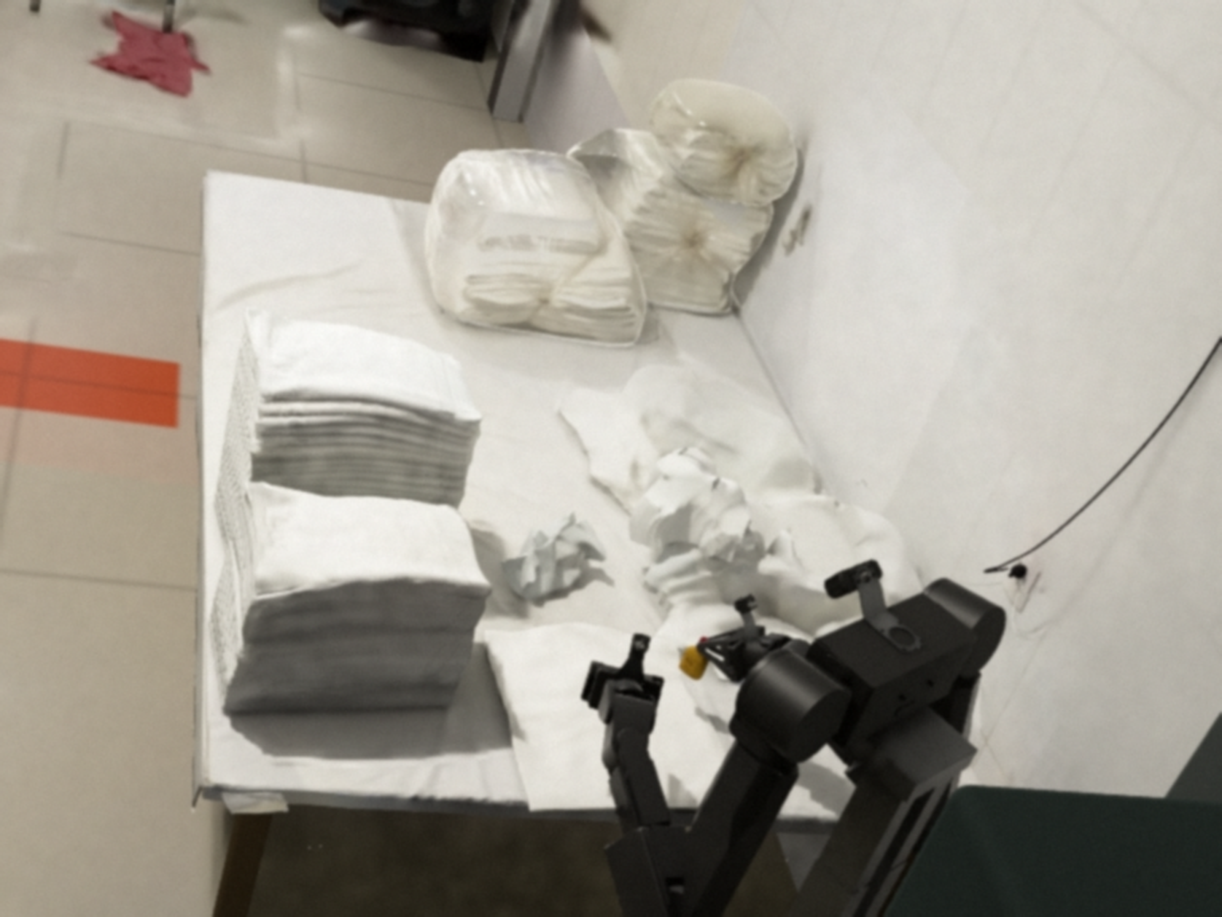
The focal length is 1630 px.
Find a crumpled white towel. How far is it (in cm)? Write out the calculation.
Position in the image: (707, 518)
Endpoints: (644, 491), (750, 514)
Apparent span = sqrt((750 - 644)^2 + (514 - 491)^2) = 108 px
True span ≈ 20.5 cm
Depth = focal length * true span / apparent span = 1630 * 20.5 / 108 = 309.4 cm
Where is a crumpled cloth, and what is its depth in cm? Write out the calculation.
Position in the image: (556, 545)
Endpoints: (511, 587), (591, 526)
Apparent span = sqrt((591 - 511)^2 + (587 - 526)^2) = 101 px
True span ≈ 19.6 cm
Depth = focal length * true span / apparent span = 1630 * 19.6 / 101 = 316.3 cm
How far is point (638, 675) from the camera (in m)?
2.52
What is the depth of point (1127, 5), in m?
2.80
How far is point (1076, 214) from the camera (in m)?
2.87
